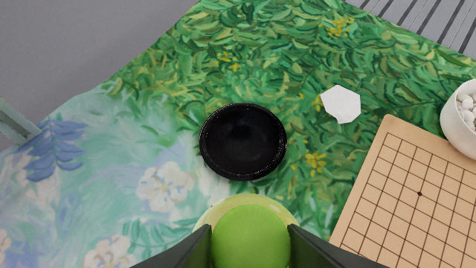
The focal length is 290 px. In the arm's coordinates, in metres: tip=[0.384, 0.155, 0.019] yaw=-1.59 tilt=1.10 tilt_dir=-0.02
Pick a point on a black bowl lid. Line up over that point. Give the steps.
Black bowl lid: at (234, 132)
Spot straight below the gripper: (245, 234)
Gap right in the image ~ -0.006 m
Gap up in the image ~ 0.191 m
Image right, in the arm's axes = (cos(yaw), sin(yaw)) = (cos(-1.59), sin(-1.59)) = (-0.019, -1.000)
Image up, in the arm's axes = (-sin(yaw), cos(yaw)) = (1.000, -0.019)
Move = gap right * image right + gap up * image up = -0.006 * (-0.019, -1.000) + 0.191 * (1.000, -0.019) = (0.191, 0.002) m
Target = tip + move = (0.384, 0.155) + (0.191, 0.002) = (0.575, 0.157) m
Distance to move = sqrt(0.191**2 + 0.002**2) = 0.191 m
Lined up before moving (within 0.02 m)? 0.191 >= 0.02, so no
